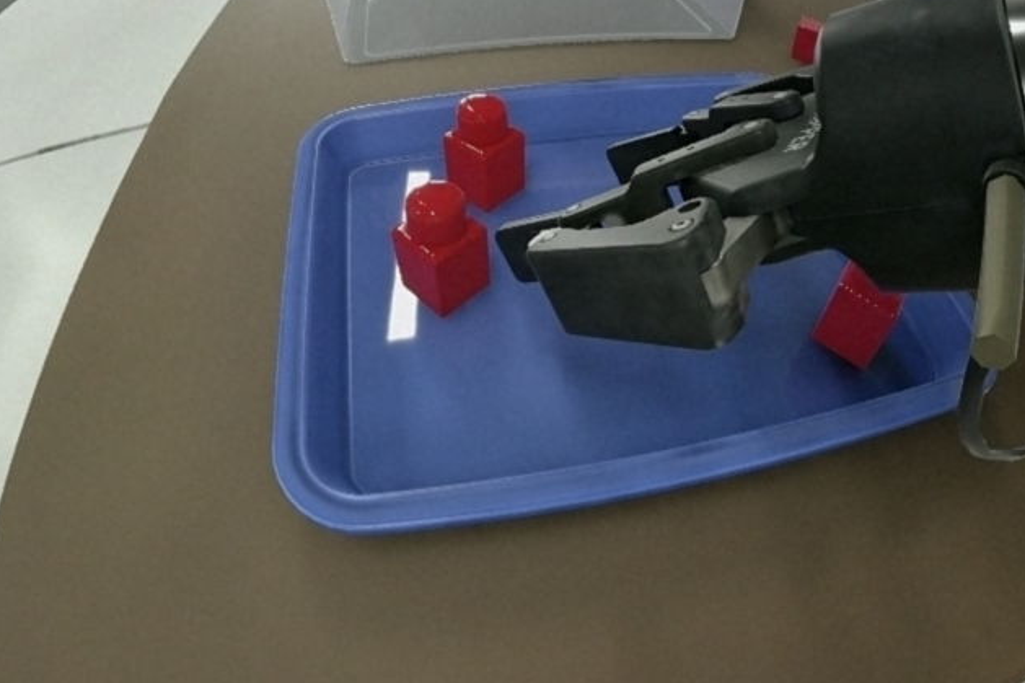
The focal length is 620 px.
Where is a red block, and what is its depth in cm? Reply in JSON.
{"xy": [478, 170], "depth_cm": 31.6}
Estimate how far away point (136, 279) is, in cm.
33.9
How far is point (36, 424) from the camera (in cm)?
27.7
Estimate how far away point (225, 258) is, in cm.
34.1
